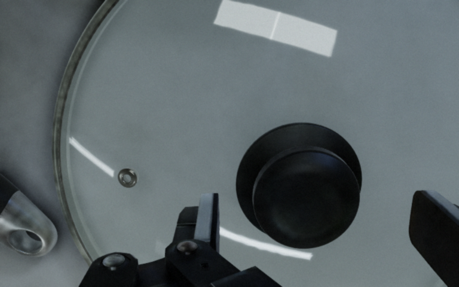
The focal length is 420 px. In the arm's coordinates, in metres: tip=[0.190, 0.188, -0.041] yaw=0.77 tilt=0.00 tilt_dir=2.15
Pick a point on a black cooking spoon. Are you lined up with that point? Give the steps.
Black cooking spoon: at (23, 208)
Where the gripper would land: (305, 199)
Error right in the image ≈ -0.139 m
Error up in the image ≈ -0.023 m
Image right, in the arm's axes = (cos(yaw), sin(yaw)) = (cos(0.77), sin(0.77)) = (0.718, 0.696)
Image up, in the arm's axes = (-sin(yaw), cos(yaw)) = (-0.696, 0.718)
Move = error right × image right + error up × image up = -0.139 × (0.718, 0.696) + (-0.023) × (-0.696, 0.718) = (-0.084, -0.113) m
Goal = tip + move = (0.190, 0.188) + (-0.084, -0.113) = (0.106, 0.075) m
Distance to move = √((-0.084)² + (-0.113)²) = 0.141 m
Lined up (within 0.02 m)? 0.141 ≥ 0.02, so no
